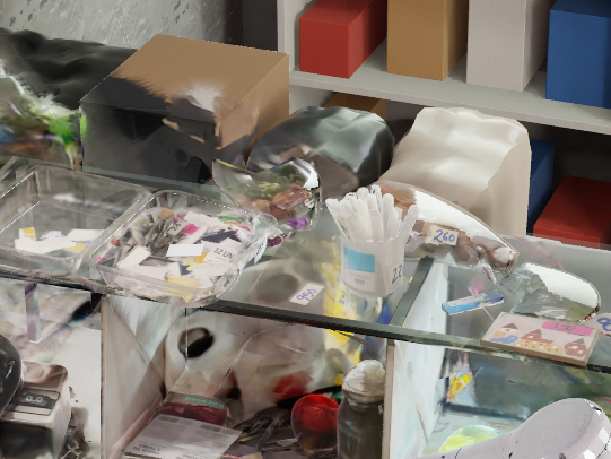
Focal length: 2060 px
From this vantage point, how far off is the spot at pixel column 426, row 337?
~2.46 m.
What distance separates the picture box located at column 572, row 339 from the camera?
~2.44 m.
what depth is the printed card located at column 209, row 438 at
~2.74 m.
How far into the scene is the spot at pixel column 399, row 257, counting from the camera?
~2.53 m.
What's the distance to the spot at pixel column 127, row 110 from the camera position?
~2.90 m.
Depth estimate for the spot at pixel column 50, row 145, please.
~3.02 m.
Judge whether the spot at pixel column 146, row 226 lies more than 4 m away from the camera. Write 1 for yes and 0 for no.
0
